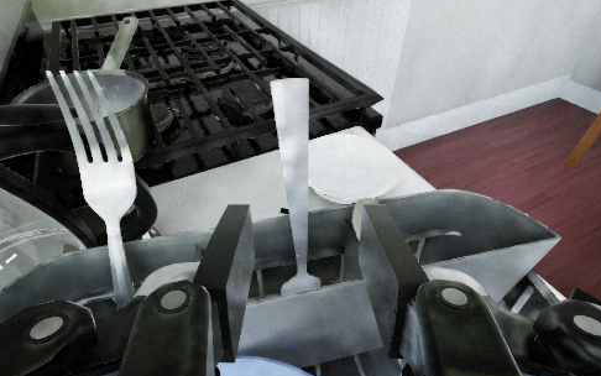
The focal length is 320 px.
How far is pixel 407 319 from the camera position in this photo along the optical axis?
0.066 m

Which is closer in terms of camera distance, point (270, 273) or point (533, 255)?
point (533, 255)

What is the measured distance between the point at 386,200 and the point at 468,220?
0.209 ft

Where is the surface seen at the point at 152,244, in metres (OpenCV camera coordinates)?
(-0.088, 0.033, 0.190)

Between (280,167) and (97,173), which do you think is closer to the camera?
(97,173)

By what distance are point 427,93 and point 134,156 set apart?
179.8cm

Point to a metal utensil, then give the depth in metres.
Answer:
(287, 116), 0.165 metres

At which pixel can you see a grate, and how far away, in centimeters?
(61,25), 85.5 centimeters

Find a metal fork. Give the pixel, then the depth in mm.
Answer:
(98, 181), 167 mm

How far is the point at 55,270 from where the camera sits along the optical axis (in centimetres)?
17.9

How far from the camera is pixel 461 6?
1.580m

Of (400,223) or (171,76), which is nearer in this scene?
(400,223)

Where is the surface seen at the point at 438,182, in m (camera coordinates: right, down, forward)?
(0.772, -0.031, 1.810)

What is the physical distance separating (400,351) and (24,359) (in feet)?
0.219

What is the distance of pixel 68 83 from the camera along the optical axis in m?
0.136

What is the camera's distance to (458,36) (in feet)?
5.547

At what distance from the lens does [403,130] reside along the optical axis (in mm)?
1948

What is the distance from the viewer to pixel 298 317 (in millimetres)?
170

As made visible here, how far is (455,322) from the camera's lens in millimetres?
51

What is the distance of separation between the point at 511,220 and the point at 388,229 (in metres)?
0.165
